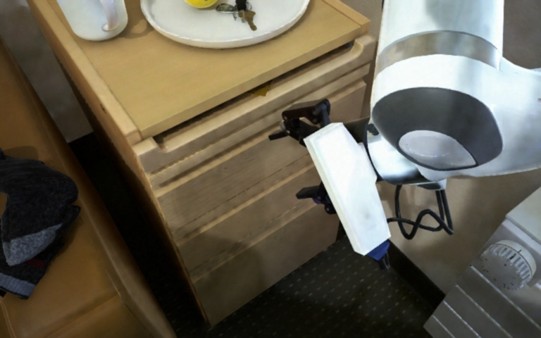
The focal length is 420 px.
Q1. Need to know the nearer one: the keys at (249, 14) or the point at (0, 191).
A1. The point at (0, 191).

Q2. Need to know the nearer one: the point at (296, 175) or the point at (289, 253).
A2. The point at (296, 175).

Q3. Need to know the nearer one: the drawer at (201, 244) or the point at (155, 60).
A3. The point at (155, 60).

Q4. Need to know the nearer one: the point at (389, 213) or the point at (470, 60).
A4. The point at (470, 60).

